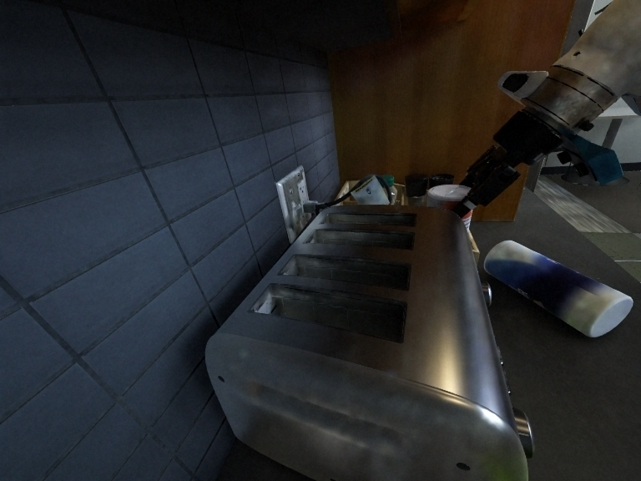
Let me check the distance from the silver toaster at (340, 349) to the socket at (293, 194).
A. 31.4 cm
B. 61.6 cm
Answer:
A
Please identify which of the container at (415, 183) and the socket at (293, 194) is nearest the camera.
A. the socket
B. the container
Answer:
A
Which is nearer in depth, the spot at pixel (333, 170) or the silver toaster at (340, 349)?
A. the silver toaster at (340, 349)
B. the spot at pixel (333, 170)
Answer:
A
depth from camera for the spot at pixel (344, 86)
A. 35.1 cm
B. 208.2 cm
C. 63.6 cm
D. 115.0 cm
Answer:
C
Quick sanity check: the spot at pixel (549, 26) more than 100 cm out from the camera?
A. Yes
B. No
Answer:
B
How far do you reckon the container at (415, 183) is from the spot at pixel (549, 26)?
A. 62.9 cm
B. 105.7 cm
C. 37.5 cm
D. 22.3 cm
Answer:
C
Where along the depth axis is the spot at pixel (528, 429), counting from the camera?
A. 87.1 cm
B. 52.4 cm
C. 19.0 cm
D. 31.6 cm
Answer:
C
